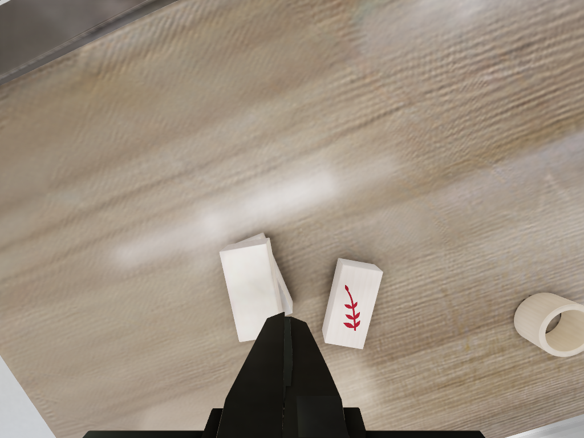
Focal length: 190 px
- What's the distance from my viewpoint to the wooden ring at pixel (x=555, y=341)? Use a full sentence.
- Looking through the camera, the wooden ring at pixel (x=555, y=341) is about 144 mm away.
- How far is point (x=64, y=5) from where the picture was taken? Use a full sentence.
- The z-distance from the camera to point (x=64, y=5) is 116 mm.
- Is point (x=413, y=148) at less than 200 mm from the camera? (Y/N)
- Y.
